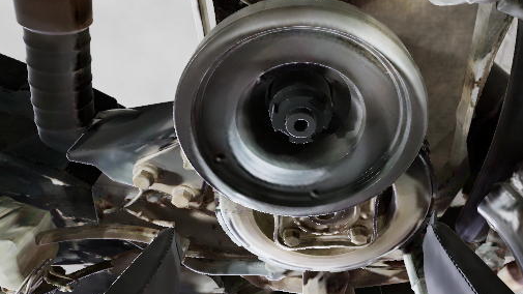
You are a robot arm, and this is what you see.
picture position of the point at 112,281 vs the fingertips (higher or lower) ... lower
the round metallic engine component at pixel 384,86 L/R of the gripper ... right
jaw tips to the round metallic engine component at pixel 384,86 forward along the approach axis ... 2.6 inches
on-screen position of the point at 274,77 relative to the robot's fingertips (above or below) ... above
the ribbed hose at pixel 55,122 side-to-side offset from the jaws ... 6.9 inches left
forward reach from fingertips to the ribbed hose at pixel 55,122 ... 5.9 inches
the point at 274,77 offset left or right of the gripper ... 0.5 inches left
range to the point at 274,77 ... 6.6 inches
